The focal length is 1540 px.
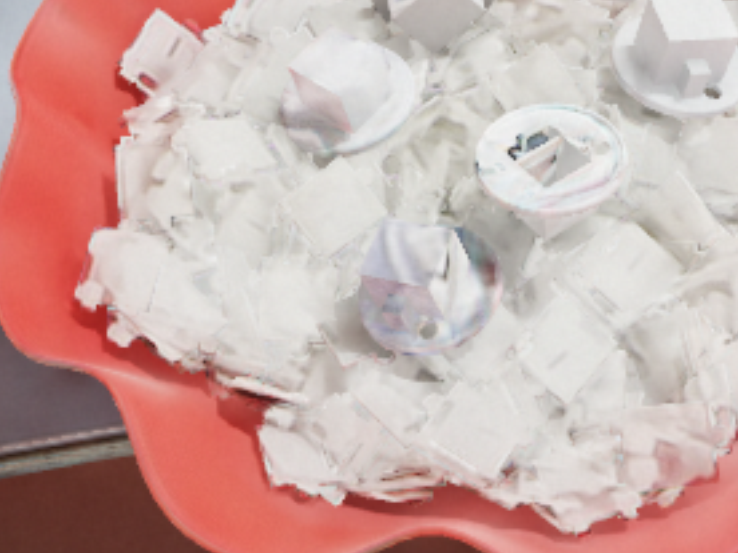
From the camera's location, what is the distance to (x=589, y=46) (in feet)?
1.223

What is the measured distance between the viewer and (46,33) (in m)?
0.377

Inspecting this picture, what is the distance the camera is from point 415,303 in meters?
0.328

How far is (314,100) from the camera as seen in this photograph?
0.360 m

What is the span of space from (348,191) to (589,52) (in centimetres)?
7.0

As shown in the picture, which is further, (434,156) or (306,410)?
(434,156)

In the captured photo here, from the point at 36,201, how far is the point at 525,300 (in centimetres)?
11.1

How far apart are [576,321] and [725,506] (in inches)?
2.20

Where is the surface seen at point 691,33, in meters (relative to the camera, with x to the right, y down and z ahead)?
(0.072, -0.054, 0.344)

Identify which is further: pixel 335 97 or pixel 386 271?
pixel 335 97

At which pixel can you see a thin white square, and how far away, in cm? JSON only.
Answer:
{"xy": [348, 335], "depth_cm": 33.8}

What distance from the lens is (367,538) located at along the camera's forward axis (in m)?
0.306

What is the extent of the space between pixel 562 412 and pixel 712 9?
0.099 m

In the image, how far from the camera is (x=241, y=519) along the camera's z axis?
0.305m

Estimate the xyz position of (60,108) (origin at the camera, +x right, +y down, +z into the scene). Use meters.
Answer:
(-0.073, -0.040, 0.368)

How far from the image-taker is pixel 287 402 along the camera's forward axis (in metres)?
0.335

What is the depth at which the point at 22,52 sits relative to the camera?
370mm

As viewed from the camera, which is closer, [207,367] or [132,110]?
[207,367]

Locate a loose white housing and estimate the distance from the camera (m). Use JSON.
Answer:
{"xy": [549, 153], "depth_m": 0.339}
